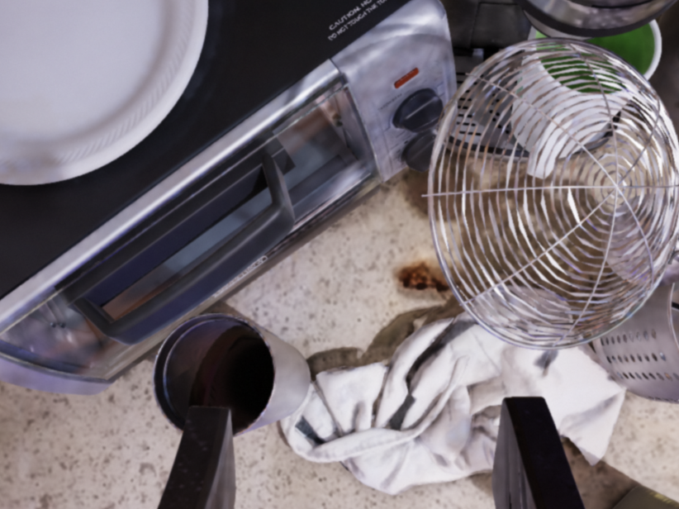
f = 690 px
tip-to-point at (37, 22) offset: 20 cm to the left / 2 cm up / 38 cm forward
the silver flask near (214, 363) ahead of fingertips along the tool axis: 35 cm
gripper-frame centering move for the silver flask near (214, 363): 10 cm to the left / 23 cm down
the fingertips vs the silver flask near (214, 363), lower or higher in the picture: lower
